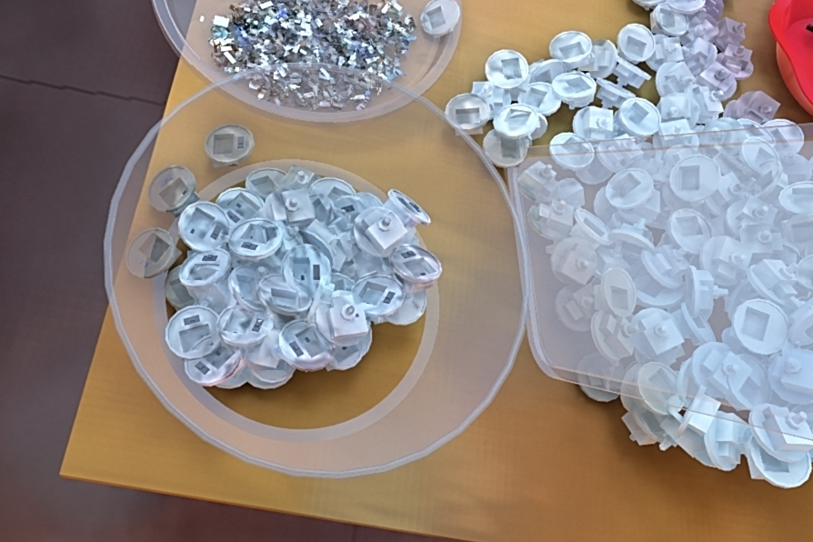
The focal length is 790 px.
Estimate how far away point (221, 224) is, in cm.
48.4
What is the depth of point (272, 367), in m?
0.46
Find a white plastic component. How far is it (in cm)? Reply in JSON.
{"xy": [372, 227], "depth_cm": 46.6}
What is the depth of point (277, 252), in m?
0.47
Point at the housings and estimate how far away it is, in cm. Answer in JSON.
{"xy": [306, 276], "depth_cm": 46.6}
